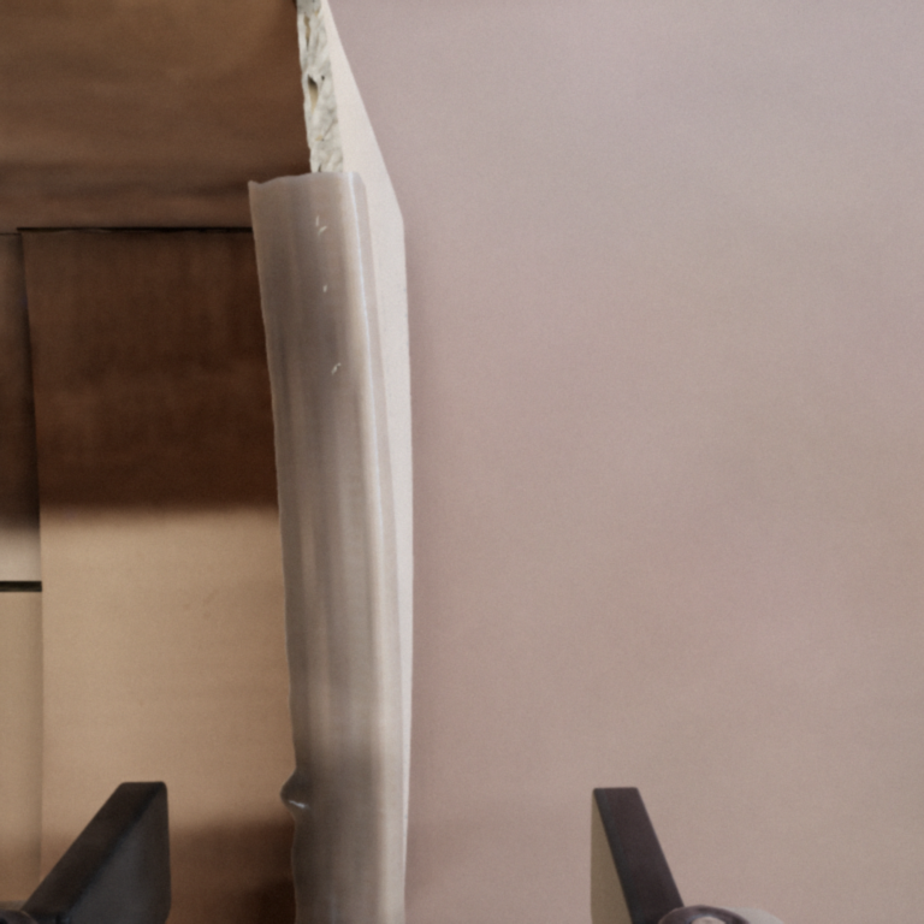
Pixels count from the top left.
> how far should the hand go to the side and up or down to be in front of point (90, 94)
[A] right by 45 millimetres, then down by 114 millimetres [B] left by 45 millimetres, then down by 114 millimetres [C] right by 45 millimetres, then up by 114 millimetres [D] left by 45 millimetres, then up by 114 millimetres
[D]
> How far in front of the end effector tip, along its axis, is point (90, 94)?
8 millimetres
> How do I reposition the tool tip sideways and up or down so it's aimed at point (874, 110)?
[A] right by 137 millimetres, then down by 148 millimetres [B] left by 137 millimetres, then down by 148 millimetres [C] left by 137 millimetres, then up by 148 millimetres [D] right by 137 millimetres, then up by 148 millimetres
[D]
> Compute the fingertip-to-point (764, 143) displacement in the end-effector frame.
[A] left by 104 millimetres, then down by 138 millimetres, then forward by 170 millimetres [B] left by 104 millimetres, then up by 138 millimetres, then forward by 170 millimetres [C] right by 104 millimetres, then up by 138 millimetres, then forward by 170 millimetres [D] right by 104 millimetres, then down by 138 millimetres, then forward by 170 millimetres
[C]
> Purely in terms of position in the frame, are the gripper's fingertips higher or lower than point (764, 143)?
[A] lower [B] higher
[A]
